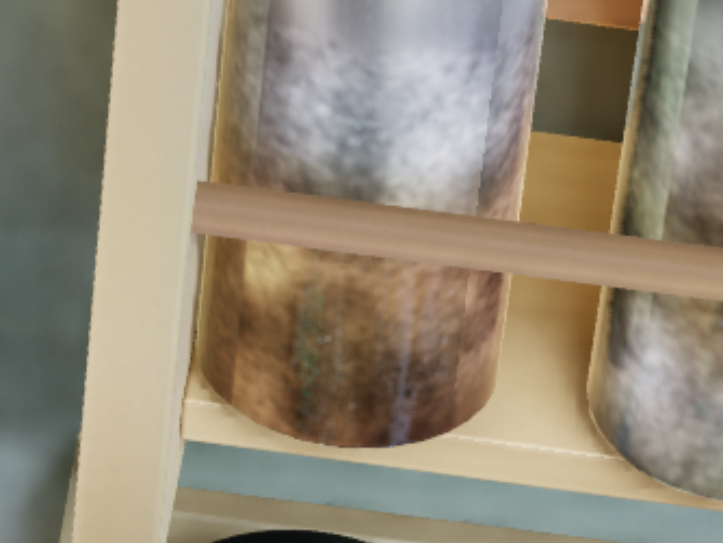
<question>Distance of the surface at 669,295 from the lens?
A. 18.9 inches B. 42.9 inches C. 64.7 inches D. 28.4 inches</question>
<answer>D</answer>
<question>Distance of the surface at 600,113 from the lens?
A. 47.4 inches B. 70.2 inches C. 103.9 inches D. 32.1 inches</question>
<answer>D</answer>
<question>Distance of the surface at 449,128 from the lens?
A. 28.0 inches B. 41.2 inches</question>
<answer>A</answer>
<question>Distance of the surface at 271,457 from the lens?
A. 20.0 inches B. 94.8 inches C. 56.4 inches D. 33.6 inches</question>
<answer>D</answer>
